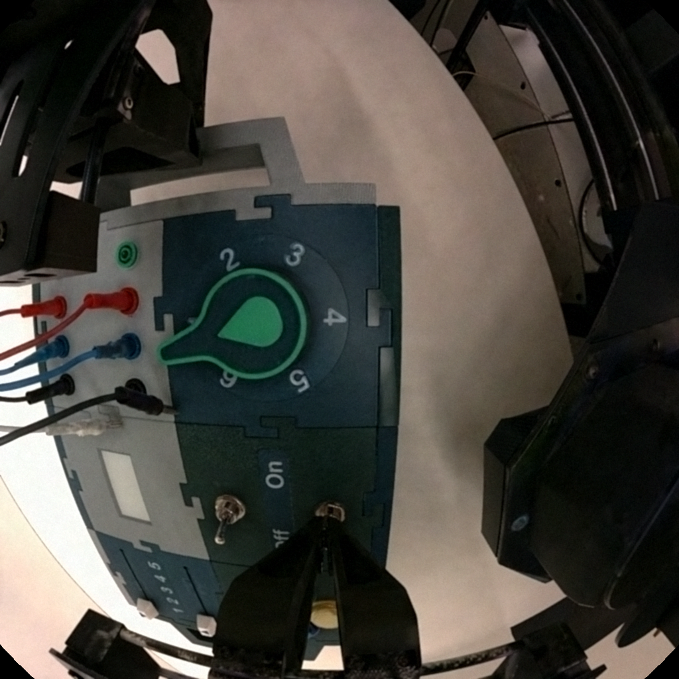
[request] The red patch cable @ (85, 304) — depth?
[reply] 9.7 cm.
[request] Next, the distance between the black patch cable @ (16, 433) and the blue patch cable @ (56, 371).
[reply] 3.6 cm.
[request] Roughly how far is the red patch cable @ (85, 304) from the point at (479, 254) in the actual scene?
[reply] 23.8 cm.
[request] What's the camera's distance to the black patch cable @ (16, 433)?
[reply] 5.6 cm.
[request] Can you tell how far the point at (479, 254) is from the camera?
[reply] 21.0 cm.
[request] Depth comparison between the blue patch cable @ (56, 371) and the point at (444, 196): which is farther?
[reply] The point at (444, 196).
